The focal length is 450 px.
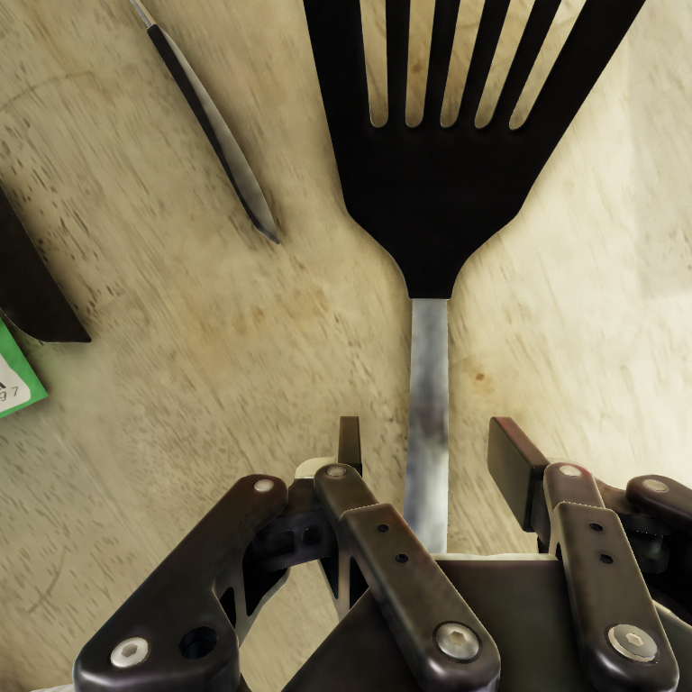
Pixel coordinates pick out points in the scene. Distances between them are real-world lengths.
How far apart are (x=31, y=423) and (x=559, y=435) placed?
217 mm

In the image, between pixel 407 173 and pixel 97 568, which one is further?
pixel 97 568

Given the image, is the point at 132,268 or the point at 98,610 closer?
the point at 132,268

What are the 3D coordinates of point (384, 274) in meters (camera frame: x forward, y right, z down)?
(0.171, 0.015, -0.027)

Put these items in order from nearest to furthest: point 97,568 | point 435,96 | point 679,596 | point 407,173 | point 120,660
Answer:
point 120,660 → point 679,596 → point 435,96 → point 407,173 → point 97,568

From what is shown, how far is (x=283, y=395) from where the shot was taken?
0.182 metres

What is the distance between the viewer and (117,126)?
0.162m

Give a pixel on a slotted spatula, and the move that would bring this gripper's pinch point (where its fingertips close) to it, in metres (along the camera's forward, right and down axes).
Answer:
(467,171), offset (-0.016, 0.013, -0.094)

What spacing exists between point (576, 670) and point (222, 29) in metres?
0.196

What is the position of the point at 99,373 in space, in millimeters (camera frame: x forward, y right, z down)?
(181, -99, 11)

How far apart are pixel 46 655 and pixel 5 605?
0.031 metres

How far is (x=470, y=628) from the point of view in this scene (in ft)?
0.218

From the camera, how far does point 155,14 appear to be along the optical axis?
0.507 feet

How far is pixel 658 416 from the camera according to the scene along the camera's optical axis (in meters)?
0.182

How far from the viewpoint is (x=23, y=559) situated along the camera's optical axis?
199mm

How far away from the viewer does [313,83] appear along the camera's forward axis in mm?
158

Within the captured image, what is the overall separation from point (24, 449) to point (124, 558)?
6.3 cm

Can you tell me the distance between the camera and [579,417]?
7.17 inches
